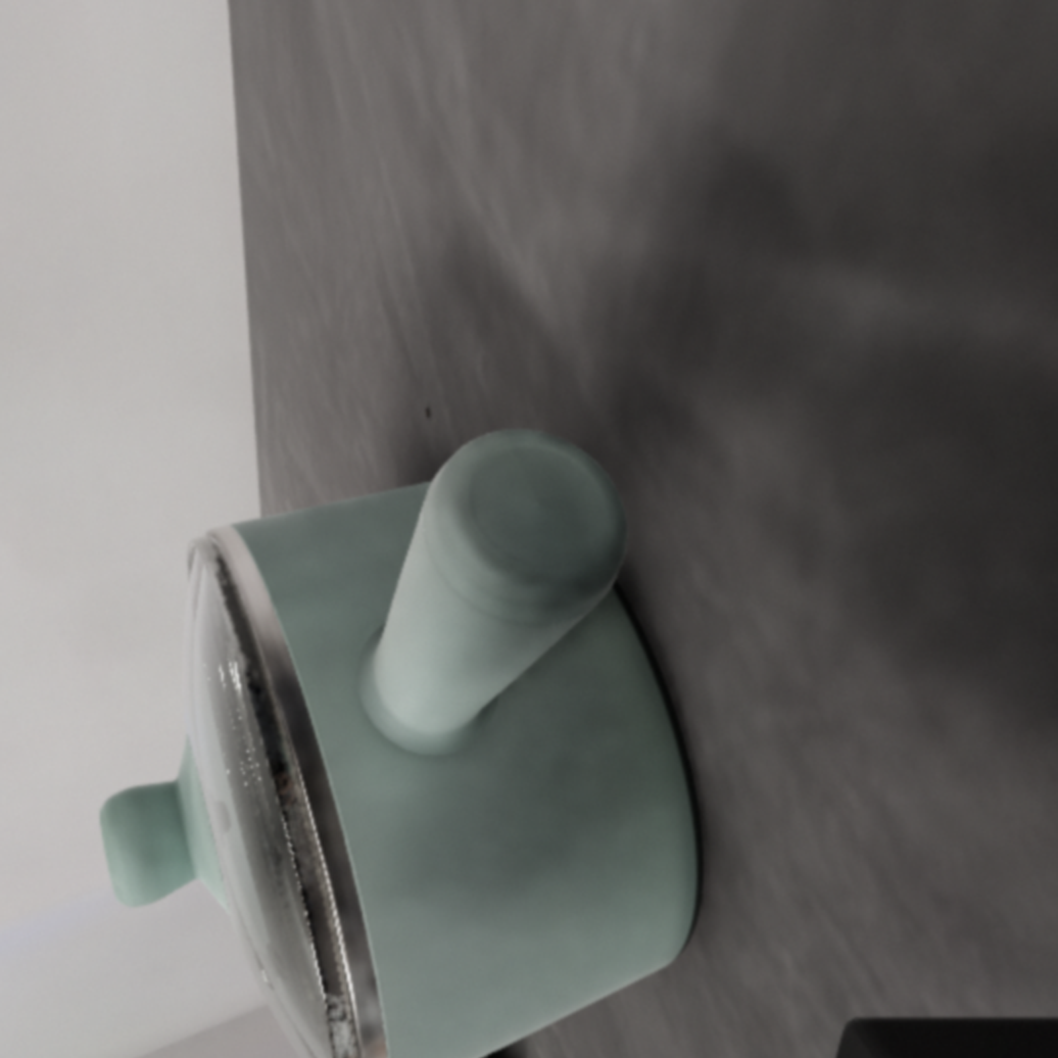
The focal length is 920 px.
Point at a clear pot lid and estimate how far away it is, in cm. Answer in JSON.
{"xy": [267, 870], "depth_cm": 20.2}
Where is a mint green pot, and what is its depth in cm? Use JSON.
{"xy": [475, 925], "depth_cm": 19.8}
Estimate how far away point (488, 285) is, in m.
0.266
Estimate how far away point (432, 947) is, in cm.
19.5
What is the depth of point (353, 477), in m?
0.456
